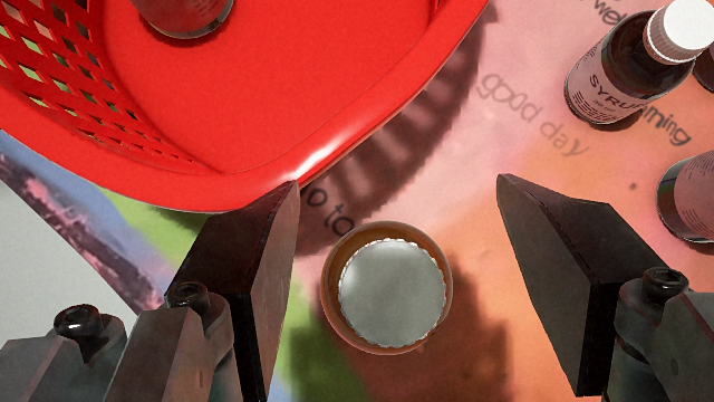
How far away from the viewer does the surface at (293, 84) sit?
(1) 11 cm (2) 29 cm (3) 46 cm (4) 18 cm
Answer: 2
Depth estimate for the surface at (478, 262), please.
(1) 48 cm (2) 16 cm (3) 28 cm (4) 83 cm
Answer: 3
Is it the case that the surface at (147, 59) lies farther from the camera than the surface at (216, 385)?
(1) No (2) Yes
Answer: 2
